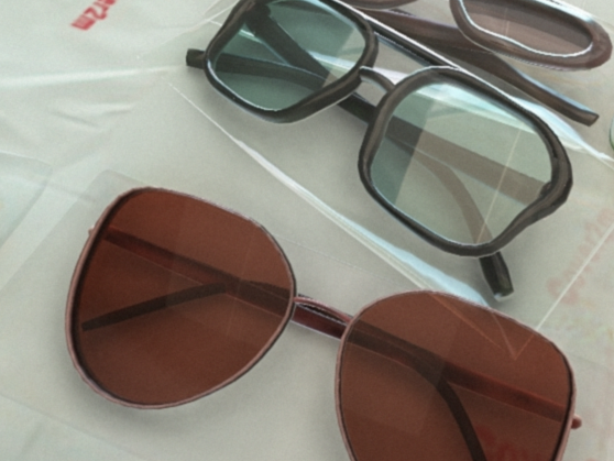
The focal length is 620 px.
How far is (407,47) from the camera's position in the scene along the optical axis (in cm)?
20.2

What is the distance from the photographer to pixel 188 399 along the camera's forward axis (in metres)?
0.165

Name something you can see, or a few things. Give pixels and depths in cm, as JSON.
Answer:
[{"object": "reddish-brown sunglasses", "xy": [477, 405], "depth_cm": 15.3}]

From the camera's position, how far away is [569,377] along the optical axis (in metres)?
0.153

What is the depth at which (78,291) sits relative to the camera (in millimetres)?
179

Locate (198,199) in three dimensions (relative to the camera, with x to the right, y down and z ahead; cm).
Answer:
(-2.8, -0.9, 17.2)

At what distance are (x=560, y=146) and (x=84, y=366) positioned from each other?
146 mm

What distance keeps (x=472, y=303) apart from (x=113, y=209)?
3.96 inches

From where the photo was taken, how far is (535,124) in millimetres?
181

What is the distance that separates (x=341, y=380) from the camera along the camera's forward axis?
15.9cm

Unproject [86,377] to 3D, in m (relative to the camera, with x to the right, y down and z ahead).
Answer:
(-0.056, 0.037, 0.173)

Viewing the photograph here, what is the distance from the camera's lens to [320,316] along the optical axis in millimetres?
185

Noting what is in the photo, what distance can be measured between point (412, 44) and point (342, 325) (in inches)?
3.76

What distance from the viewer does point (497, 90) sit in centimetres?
18.6
